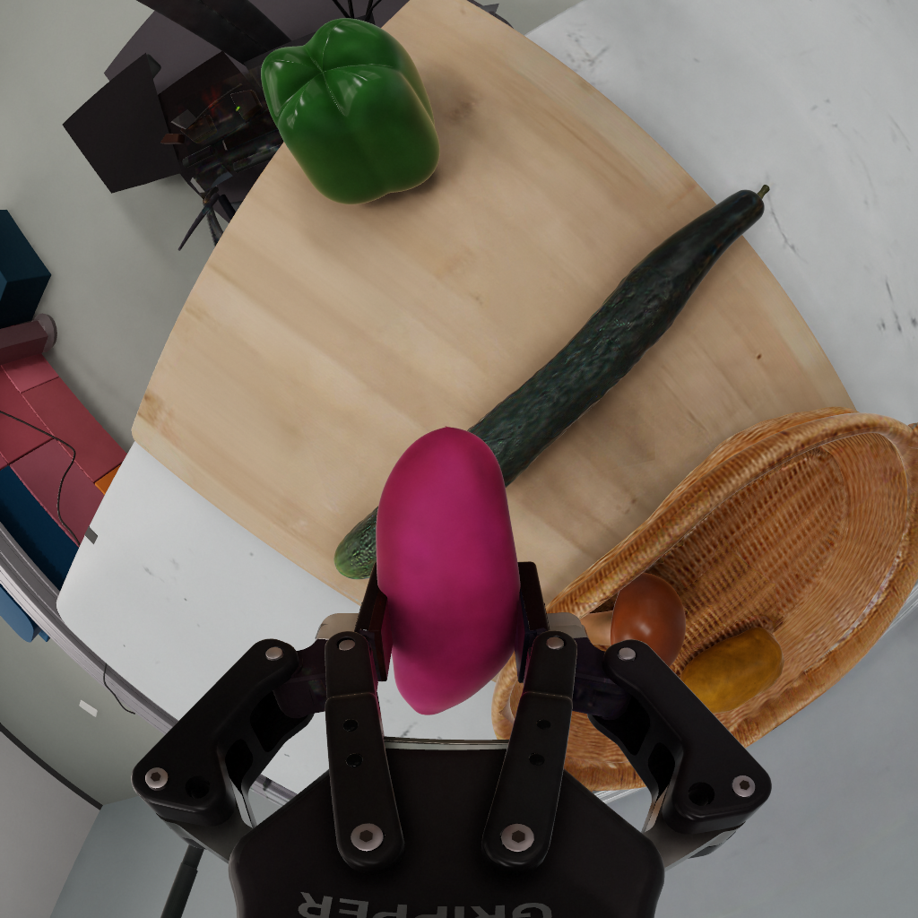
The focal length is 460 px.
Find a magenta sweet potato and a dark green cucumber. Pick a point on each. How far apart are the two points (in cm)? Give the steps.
Magenta sweet potato: at (428, 489), depth ≈ 12.4 cm
Dark green cucumber: at (651, 295), depth ≈ 20.2 cm
Difference across the image ≈ 13.3 cm
Depth difference = 20.2 − 12.4 = 7.8 cm
Distance = √(difference across the image² + depth difference²) = √(13.3² + 7.8²) = 15.4 cm
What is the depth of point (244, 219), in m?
0.220
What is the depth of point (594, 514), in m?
0.288
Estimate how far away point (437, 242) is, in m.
0.226
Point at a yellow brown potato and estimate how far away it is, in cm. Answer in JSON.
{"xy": [755, 653], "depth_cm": 28.5}
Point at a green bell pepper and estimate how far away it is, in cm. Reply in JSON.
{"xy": [327, 82], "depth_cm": 13.0}
